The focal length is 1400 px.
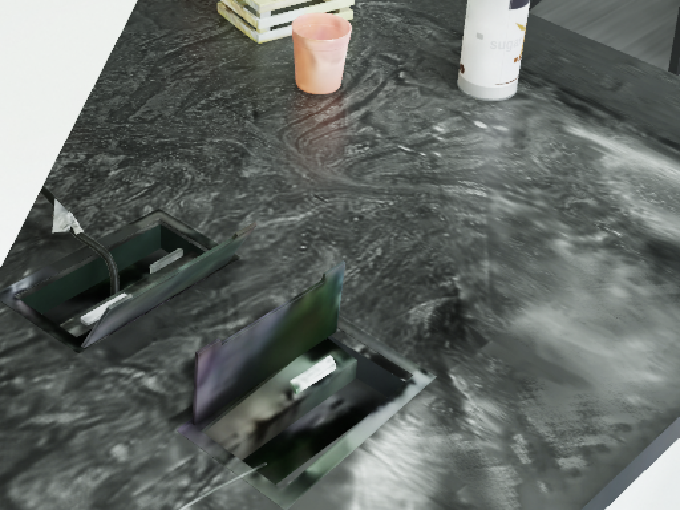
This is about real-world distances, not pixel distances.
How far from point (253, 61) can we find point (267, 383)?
0.626m

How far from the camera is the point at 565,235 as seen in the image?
156.5cm

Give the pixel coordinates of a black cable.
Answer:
(67,226)

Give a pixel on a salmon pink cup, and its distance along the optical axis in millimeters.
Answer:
(315, 37), 1800 millimeters

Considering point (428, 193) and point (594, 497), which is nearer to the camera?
point (594, 497)

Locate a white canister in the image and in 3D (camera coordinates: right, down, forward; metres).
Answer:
(486, 55), at (0.184, -0.251, 1.758)

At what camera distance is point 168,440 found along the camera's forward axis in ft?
4.162

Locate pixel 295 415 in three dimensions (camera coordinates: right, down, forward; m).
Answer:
(-0.043, 0.153, 1.340)

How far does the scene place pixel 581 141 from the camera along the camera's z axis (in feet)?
5.675

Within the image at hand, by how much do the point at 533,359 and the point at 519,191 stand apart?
0.300 m

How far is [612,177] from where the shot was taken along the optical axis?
1668mm

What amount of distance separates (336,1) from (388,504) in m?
0.900

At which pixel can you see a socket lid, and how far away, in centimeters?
(211, 388), 127.5 centimeters

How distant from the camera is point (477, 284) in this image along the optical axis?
1.482 meters

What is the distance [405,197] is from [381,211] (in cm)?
4.3

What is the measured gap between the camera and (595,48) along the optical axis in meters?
1.930

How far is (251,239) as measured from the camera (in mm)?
1523

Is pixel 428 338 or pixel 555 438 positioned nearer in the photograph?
pixel 555 438

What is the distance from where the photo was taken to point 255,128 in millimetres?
1709

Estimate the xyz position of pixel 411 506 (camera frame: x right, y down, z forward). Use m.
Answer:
(0.062, 0.220, 1.220)
